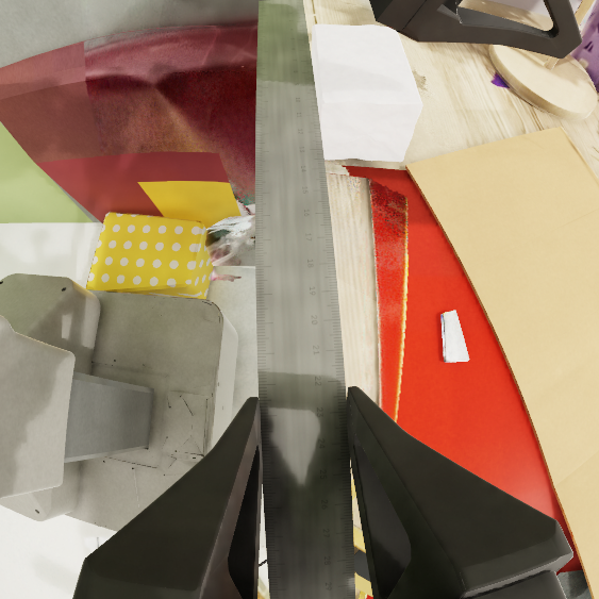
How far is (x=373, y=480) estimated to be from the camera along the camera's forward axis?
95 millimetres

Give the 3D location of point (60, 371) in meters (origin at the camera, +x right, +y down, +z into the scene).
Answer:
(-0.263, 0.084, 0.356)

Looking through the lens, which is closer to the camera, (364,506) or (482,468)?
(364,506)

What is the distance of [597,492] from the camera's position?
0.525 ft

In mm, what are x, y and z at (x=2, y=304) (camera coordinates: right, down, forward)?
(-565, 20, 566)

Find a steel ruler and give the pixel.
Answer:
(311, 390)

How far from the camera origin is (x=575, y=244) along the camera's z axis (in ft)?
0.691

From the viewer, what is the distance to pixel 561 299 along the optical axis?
19.9 centimetres

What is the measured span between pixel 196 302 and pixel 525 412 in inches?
25.39

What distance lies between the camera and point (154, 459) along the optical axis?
0.646m

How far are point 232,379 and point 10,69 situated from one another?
790 millimetres

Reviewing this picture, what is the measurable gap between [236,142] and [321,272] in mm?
544

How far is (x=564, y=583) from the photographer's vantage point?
0.482ft

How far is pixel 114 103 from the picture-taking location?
499 mm

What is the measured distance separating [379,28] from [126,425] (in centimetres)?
62.8

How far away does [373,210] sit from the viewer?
0.720 feet

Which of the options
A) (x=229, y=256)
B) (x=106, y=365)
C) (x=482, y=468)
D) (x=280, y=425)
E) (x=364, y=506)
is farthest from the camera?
(x=229, y=256)
